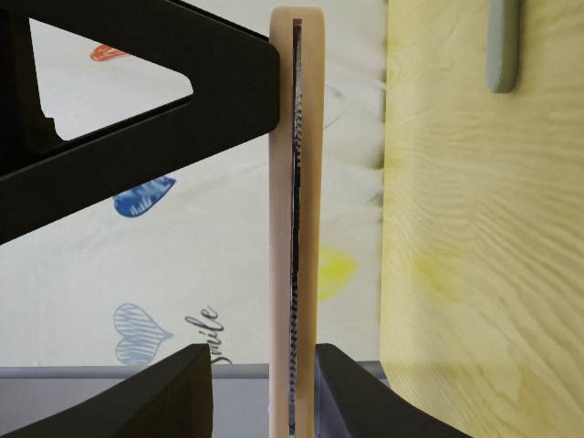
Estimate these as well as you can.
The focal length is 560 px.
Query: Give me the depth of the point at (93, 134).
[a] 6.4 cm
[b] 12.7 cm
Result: [b] 12.7 cm
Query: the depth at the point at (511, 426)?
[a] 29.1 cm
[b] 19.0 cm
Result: [a] 29.1 cm
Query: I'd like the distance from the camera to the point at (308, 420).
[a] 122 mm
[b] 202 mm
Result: [a] 122 mm
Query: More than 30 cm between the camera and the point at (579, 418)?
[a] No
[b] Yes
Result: [a] No
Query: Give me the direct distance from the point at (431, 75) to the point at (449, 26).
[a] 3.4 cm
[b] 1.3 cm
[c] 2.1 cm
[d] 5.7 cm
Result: [d] 5.7 cm
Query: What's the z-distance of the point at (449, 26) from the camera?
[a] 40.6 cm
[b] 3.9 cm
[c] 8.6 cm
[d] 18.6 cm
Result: [a] 40.6 cm
